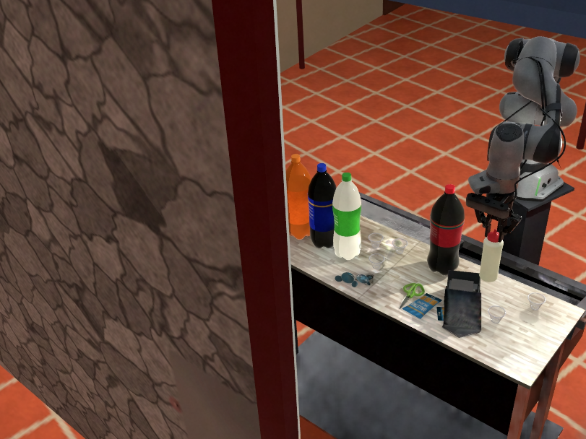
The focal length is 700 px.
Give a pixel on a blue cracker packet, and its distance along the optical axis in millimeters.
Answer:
(425, 302), 2249 millimeters

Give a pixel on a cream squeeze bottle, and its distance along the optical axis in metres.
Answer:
(494, 254), 2.104 metres

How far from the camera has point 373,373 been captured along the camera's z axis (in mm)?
3175

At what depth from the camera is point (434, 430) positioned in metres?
2.92

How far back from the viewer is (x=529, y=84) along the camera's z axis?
2033mm

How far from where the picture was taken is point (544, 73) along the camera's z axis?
6.644 feet

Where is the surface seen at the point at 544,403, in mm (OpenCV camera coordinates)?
(842, 616, 2381)

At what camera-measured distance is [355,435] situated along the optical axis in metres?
2.91

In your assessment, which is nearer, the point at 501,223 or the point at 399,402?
the point at 501,223

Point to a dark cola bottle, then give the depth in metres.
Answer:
(449, 241), 2.254 metres

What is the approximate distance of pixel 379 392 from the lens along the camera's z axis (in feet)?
10.13

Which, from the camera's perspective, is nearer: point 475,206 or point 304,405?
point 475,206

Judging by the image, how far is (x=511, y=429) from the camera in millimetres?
2169

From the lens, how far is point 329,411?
301.6 cm

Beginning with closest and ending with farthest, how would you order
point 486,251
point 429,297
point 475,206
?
point 475,206
point 486,251
point 429,297

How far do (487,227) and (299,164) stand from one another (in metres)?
0.67

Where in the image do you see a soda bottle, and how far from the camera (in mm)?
(344, 194), 2283 mm

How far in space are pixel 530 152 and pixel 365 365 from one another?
1.57 metres

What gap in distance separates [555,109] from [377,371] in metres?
1.61

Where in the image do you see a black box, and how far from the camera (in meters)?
[456, 318], 2.172 meters

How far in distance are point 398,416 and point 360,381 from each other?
0.796ft

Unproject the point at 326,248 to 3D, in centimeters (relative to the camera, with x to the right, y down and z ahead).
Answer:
(12.1, 10.1, 249.2)
